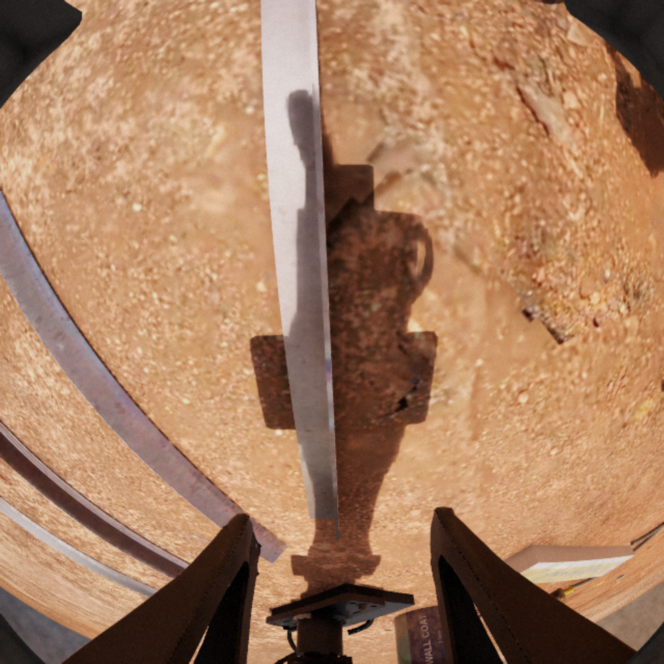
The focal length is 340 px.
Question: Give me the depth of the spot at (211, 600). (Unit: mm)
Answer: around 52 millimeters

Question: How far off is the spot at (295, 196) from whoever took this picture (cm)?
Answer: around 13.8 centimeters

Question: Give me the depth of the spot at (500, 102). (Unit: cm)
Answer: around 11.8 centimeters

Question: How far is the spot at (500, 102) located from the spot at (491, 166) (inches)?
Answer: around 1.3 inches

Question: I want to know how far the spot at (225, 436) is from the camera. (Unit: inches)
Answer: around 8.2 inches

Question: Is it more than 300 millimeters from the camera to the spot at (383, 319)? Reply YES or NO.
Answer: NO

